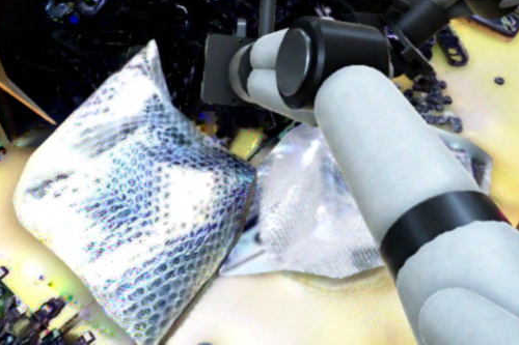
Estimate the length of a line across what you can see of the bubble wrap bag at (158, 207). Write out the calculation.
True size ≈ 21.9 cm
Endpoints: (71, 114), (216, 269)
Size in pixels = sqrt((216 - 71)^2 + (269 - 114)^2) = 212 px
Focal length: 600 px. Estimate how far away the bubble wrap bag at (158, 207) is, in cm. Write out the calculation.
Distance = focal length * true size / size in pixels = 600 * 21.9 / 212 = 62.0 cm
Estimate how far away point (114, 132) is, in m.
0.615
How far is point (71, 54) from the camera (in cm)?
67.4
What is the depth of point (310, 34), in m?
0.390
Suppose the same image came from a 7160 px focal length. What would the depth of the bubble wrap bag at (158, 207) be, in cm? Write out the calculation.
Distance = focal length * true size / size in pixels = 7160 * 21.9 / 212 = 739.6 cm
